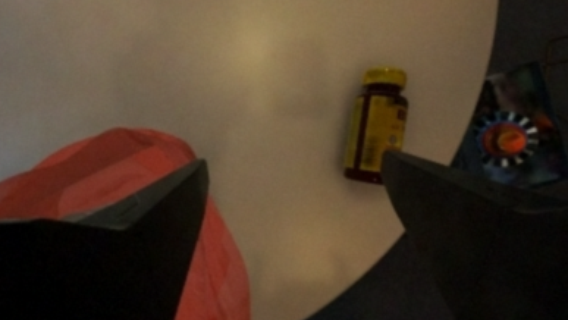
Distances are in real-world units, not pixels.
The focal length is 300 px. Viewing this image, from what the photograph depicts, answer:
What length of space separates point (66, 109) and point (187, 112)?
0.443 ft

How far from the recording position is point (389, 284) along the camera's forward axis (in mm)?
1409

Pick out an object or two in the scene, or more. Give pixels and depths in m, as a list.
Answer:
- brown bottle (370, 128): 0.277 m

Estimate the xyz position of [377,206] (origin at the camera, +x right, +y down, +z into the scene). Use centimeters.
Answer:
(9.7, 4.9, 32.4)

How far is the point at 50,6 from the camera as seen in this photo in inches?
11.97

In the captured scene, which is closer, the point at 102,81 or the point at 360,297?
the point at 102,81

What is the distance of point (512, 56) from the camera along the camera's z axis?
1.449 m

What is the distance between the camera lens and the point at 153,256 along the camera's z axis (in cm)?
6.7

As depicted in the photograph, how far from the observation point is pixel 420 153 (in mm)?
327

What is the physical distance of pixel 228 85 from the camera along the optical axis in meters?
0.315

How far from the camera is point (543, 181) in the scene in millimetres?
972

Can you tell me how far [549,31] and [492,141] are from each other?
1.038 metres

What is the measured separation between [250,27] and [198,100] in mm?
97

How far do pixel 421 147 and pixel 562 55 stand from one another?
5.427 feet

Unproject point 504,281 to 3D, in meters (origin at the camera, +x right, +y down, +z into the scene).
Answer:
(0.044, 0.025, 0.066)

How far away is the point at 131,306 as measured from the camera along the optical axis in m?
0.058

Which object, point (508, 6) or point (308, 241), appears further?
point (508, 6)
